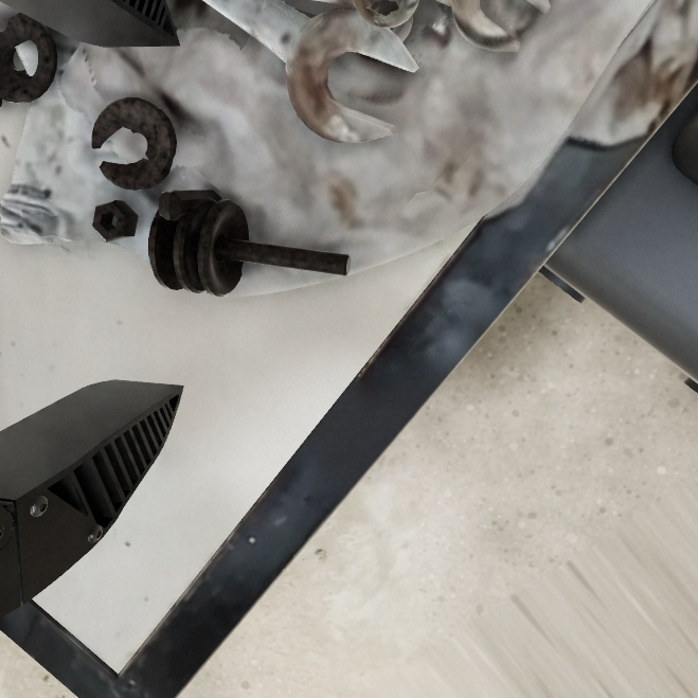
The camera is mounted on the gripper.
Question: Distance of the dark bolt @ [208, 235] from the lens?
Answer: approximately 165 millimetres

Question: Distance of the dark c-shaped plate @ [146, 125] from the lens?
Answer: approximately 192 millimetres

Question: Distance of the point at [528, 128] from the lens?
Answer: approximately 163 millimetres

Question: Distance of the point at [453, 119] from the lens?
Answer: approximately 167 millimetres

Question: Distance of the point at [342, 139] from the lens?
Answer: approximately 172 millimetres

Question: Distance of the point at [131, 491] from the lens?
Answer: approximately 147 millimetres

